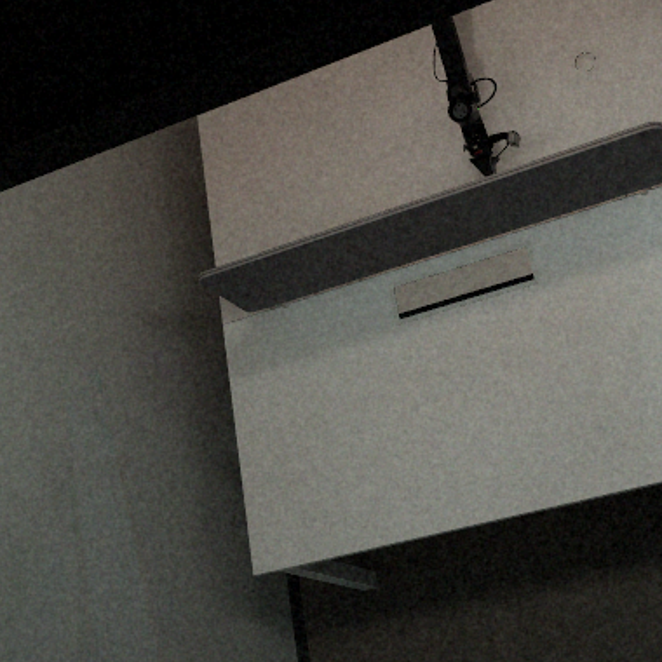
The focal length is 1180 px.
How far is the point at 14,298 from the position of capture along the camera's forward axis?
2832 mm

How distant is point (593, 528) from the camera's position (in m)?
3.543

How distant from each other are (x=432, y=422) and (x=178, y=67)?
6.623 ft

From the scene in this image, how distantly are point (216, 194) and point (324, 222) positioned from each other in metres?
0.383

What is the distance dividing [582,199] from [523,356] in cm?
41.4

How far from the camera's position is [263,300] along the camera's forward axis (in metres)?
3.219

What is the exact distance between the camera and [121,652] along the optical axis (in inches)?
112.48

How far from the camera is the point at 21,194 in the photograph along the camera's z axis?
298.2 cm

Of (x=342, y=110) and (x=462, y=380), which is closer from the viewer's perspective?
(x=462, y=380)

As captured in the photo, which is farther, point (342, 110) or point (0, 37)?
point (342, 110)

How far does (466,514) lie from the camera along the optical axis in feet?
9.604

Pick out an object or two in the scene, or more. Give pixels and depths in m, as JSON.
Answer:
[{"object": "cable hatch lid", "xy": [476, 277], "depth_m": 3.084}]

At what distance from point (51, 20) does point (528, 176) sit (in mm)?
1743

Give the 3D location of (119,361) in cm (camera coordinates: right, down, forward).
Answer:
(-57.7, 8.3, 321.2)

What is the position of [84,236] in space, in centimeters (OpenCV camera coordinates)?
(-67.9, -26.1, 321.9)

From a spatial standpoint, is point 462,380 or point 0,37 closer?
point 0,37

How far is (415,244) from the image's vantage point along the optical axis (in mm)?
3028

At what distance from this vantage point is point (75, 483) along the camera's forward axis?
2.866 m
